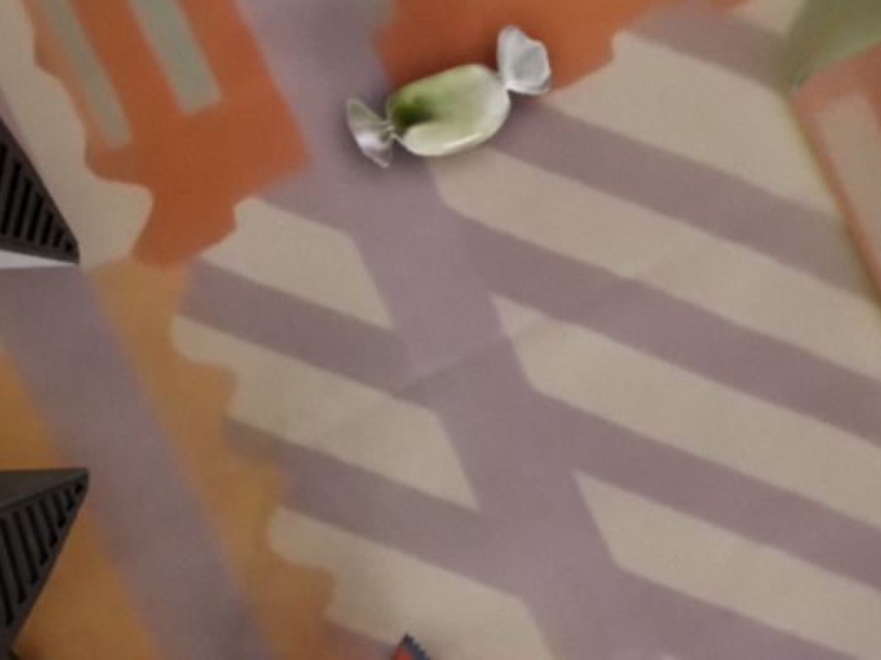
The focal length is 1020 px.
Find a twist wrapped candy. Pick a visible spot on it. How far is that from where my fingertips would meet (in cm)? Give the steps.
Where the fingertips would meet: at (18, 368), depth ≈ 20.0 cm
Twist wrapped candy: at (452, 116), depth ≈ 24.2 cm
Ahead = object depth - fingertip depth = 24.2 - 20.0 = 4.2 cm
Right of the fingertips ≈ 8.6 cm
Down from the fingertips ≈ -5.8 cm
Total distance = √(ahead² + right² + down²) = √(4.2² + 8.6² + (-5.8)²) = 11.2 cm
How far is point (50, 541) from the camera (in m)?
0.184
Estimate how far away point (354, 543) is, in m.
0.256
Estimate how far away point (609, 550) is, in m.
0.260
